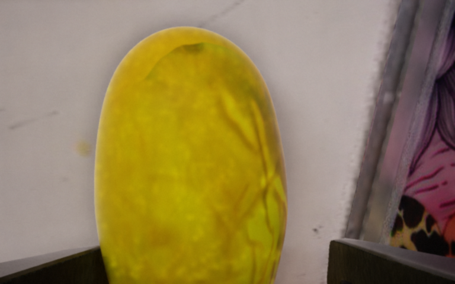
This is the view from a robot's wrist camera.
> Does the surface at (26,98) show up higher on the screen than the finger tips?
yes
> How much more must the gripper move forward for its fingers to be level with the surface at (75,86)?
1.4 centimeters
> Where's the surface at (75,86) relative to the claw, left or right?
left
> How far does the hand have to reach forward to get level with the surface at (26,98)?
1.1 centimeters
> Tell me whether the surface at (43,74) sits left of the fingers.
yes
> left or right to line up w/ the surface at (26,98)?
left
